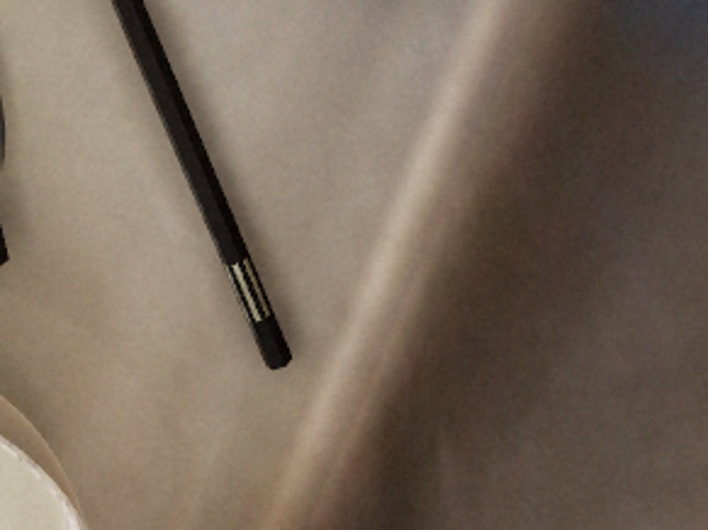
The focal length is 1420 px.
The surface at (x=660, y=203) appears at a camera distance of 252 mm.
Going straight from the dark chopstick near (x=190, y=156) to the surface at (x=139, y=100) covers 20 mm.
The surface at (x=405, y=239) has a depth from the camera of 362 mm.
Measured in 3D, the distance from the surface at (x=405, y=239) to the surface at (x=380, y=326) is 26 mm.
In camera coordinates, the dark chopstick near (x=190, y=156) has a depth of 350 mm.
